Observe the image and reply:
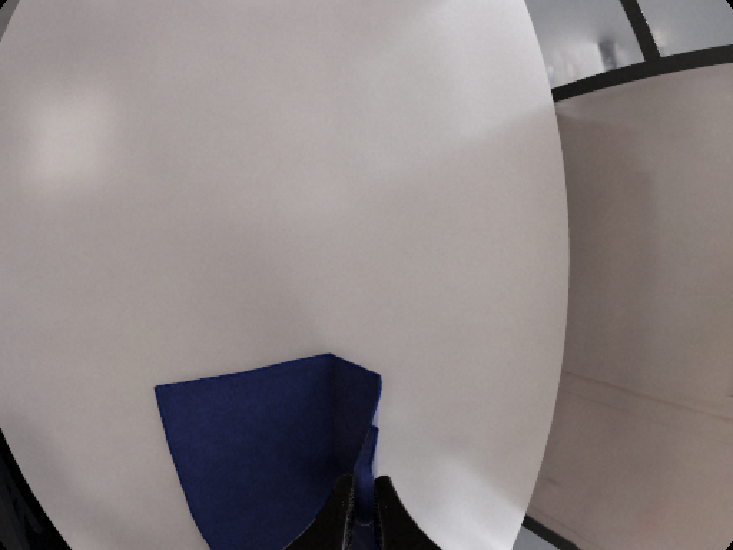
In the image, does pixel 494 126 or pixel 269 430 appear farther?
pixel 494 126

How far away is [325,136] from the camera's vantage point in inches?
9.32

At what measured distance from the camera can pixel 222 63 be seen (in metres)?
0.191

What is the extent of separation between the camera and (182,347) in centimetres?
19.7

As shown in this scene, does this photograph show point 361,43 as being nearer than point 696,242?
Yes

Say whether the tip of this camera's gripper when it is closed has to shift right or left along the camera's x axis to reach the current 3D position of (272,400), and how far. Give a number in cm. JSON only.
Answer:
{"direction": "left", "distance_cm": 7.4}

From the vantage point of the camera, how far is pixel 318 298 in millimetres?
245

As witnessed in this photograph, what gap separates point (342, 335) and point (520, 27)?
554 mm

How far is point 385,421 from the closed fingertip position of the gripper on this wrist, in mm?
175

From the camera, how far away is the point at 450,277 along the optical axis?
1.003 feet

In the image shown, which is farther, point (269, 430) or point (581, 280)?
point (581, 280)

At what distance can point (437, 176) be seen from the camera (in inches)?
11.45

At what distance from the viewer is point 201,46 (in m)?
0.180

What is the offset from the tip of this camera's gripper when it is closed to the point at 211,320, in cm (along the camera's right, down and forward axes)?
(-11.2, -6.5, 9.1)

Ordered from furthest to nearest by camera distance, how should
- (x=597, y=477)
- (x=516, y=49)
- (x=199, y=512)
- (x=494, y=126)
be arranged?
(x=597, y=477), (x=516, y=49), (x=494, y=126), (x=199, y=512)

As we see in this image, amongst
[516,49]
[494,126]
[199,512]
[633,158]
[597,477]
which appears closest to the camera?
[199,512]

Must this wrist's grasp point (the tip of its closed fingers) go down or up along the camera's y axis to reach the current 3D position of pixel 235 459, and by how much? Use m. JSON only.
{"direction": "down", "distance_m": 0.057}

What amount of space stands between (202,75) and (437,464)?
1.519 ft

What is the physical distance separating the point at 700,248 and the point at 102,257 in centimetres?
94.7

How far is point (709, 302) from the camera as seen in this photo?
380 millimetres

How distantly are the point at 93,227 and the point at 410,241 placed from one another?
0.862 ft

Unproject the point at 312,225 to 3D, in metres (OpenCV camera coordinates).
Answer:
(-0.042, -0.038, 0.238)

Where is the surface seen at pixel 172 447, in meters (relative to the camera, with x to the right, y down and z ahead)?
(-0.156, 0.139, 0.190)

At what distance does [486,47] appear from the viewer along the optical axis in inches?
12.66

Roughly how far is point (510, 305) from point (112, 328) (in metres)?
0.406

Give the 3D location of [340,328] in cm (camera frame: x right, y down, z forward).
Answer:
(-2.2, 4.4, 25.5)

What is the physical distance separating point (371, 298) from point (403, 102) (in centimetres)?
18.9
